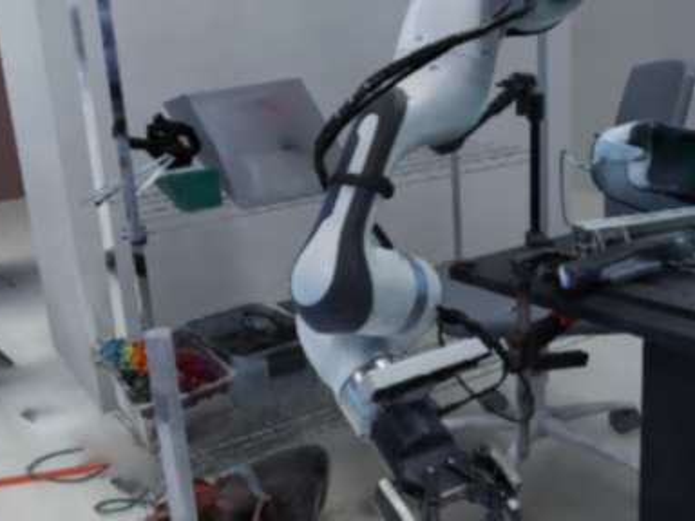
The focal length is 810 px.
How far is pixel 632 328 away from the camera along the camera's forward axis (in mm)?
827

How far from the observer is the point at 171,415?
763 millimetres

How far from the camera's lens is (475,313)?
5.638 feet

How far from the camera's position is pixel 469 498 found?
0.821 meters

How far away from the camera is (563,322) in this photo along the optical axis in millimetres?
964

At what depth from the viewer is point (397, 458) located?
81.4 centimetres

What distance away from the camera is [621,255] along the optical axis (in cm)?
90.7

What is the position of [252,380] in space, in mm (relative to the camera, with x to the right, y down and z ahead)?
(-239, 302, 2037)

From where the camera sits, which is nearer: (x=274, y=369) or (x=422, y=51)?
(x=422, y=51)

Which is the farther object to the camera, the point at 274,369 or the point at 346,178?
the point at 274,369

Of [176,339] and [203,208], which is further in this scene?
[176,339]

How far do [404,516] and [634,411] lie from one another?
5.053 ft

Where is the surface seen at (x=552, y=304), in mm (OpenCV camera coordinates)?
(228, 49, 915)

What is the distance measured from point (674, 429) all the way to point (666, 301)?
16.1cm

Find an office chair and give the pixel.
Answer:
(543,413)

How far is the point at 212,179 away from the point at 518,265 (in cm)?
105.8

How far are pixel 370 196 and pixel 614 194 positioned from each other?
18.07 inches

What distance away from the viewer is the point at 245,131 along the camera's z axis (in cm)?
187.9
